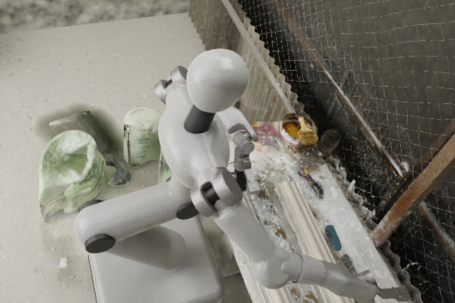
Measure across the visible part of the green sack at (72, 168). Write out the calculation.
True size ~ 36.3 cm
Opposite edges: (39, 193), (98, 150)
Size in pixels = sqrt((98 - 39)**2 + (193 - 150)**2) = 73 px
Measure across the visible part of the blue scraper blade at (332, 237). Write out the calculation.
True size ~ 10.5 cm
Opposite edges: (327, 225), (338, 250)
Size in pixels = sqrt((338 - 327)**2 + (250 - 225)**2) = 27 px
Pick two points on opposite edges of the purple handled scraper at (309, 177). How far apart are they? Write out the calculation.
True size ~ 16.7 cm
Opposite edges: (299, 164), (323, 196)
Size in pixels = sqrt((323 - 299)**2 + (196 - 164)**2) = 40 px
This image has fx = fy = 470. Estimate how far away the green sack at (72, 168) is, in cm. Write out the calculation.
Distance from the camera = focal length * true size / size in pixels = 470 * 36.3 / 73 = 233.7 cm
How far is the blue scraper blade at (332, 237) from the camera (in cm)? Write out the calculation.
Distance from the camera = focal length * true size / size in pixels = 470 * 10.5 / 27 = 182.8 cm
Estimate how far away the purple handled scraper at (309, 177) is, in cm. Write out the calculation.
Distance from the camera = focal length * true size / size in pixels = 470 * 16.7 / 40 = 196.2 cm
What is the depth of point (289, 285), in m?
1.748
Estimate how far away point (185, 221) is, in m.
2.363
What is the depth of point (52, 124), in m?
3.001
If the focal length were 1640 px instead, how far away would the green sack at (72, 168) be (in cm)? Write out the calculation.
Distance from the camera = focal length * true size / size in pixels = 1640 * 36.3 / 73 = 815.5 cm
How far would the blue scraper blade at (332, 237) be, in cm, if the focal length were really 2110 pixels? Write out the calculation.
Distance from the camera = focal length * true size / size in pixels = 2110 * 10.5 / 27 = 820.6 cm
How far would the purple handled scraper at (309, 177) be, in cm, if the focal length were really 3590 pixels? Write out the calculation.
Distance from the camera = focal length * true size / size in pixels = 3590 * 16.7 / 40 = 1498.8 cm
